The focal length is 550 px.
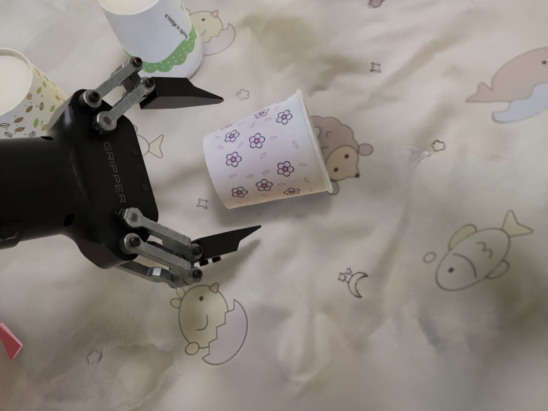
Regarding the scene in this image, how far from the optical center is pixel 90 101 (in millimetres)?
281

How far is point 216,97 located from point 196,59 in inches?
3.59

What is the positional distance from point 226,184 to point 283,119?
0.185ft

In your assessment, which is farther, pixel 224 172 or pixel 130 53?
pixel 130 53

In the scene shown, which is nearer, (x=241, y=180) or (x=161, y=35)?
(x=241, y=180)

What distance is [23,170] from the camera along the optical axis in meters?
0.24

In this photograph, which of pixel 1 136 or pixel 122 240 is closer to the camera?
pixel 122 240

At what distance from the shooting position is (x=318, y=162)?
342mm

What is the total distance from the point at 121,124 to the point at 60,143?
42mm

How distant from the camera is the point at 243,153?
35.1cm

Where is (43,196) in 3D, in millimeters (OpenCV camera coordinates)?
(-103, -4, 247)

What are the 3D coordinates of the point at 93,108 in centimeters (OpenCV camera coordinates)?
(-9.3, -5.0, 28.4)

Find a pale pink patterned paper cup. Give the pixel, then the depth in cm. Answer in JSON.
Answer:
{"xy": [246, 156], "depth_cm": 35.1}

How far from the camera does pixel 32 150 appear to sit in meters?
0.25

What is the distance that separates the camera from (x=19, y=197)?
0.785ft

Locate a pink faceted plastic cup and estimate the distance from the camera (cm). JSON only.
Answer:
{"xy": [10, 343], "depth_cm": 37.1}

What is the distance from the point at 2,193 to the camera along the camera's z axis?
23.4 centimetres

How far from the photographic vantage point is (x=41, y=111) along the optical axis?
38.2 centimetres

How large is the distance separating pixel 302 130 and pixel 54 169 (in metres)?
0.15
